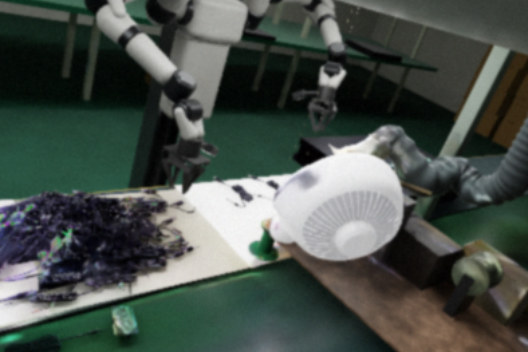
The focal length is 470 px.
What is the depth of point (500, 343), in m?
0.991
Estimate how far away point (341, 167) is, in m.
0.946
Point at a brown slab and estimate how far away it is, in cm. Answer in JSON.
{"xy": [450, 304], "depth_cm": 101.6}
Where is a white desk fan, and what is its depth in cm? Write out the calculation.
Position in the image: (369, 208)
Opposite edges: (273, 206), (403, 206)
Apparent size = 403 - 273 = 130 px
Actual size: about 26.7 cm
Depth = focal length * actual size / apparent size = 470 * 26.7 / 130 = 96.5 cm
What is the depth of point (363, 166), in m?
0.951
